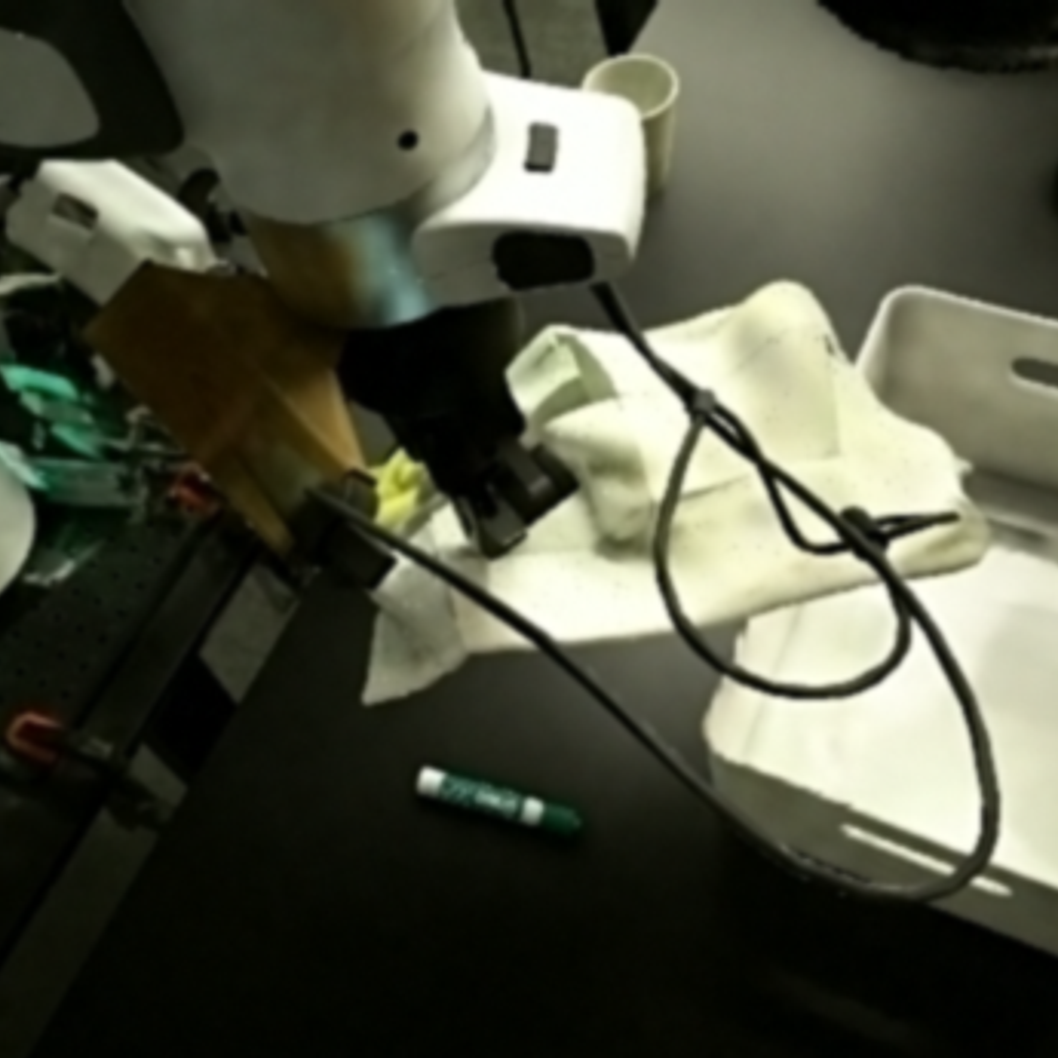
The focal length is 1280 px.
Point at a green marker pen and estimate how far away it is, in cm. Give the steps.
Position in the image: (464, 789)
Endpoints: (420, 779), (539, 813)
Size in pixels = √((539 − 420)² + (813 − 779)²) = 124 px
Actual size ≈ 9.0 cm
Distance = focal length × actual size / size in pixels = 1280 × 9.0 / 124 = 92.9 cm
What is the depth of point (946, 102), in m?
1.201
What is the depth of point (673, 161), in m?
1.214
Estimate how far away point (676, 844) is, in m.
0.904
